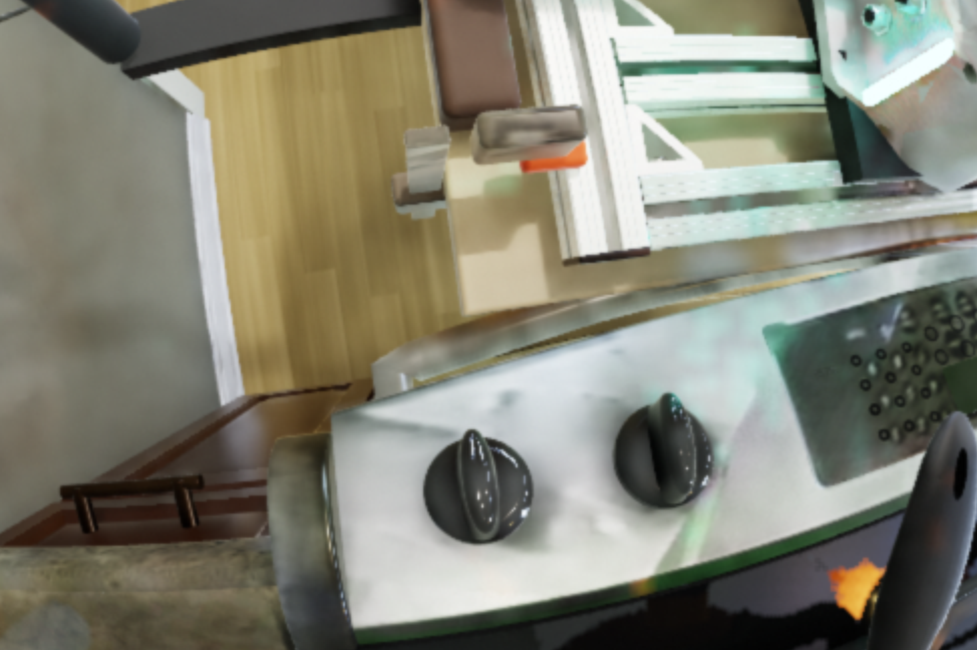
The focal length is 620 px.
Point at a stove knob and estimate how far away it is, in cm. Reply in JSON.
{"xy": [490, 472], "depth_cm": 23.0}
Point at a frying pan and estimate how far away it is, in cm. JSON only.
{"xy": [939, 514], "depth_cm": 13.3}
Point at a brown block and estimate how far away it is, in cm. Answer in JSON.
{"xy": [464, 37], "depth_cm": 28.9}
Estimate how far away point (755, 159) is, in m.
0.34
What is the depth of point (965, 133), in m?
0.24
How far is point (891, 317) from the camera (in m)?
0.29
